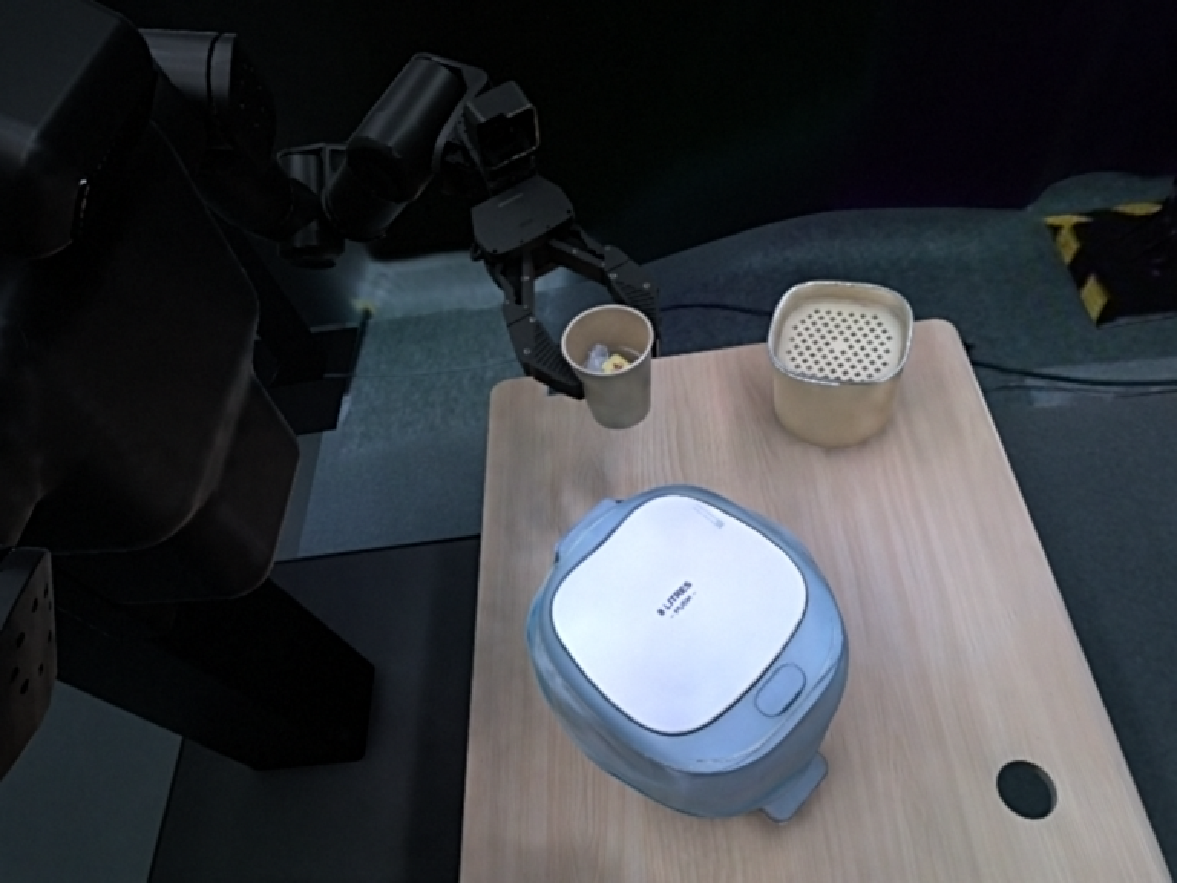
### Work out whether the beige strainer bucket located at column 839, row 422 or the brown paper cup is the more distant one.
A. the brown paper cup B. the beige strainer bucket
B. the beige strainer bucket

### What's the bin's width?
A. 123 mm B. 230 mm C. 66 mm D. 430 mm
B. 230 mm

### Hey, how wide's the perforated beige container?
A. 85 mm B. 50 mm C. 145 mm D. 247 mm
C. 145 mm

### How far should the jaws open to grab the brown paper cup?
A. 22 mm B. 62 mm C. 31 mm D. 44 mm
B. 62 mm

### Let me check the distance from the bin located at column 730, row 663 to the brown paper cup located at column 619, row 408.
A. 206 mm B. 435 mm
A. 206 mm

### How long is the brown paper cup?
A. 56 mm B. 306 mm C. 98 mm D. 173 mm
C. 98 mm

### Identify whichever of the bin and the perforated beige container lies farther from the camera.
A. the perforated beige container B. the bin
A. the perforated beige container

